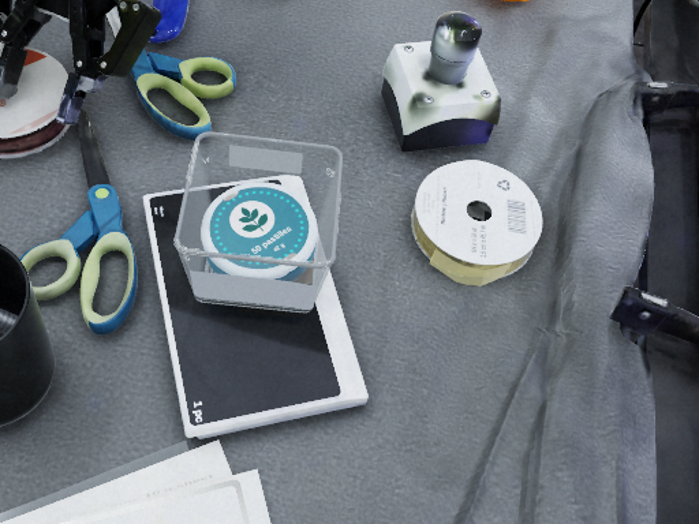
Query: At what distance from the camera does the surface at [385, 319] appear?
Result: 62.0 centimetres
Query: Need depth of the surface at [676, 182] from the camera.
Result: 72.3 centimetres
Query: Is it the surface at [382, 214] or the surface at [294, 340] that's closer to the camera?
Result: The surface at [294, 340]
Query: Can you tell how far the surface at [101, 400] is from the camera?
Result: 56.0 centimetres
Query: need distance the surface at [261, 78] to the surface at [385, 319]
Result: 25.5 centimetres
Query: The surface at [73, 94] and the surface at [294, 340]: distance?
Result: 24.9 centimetres
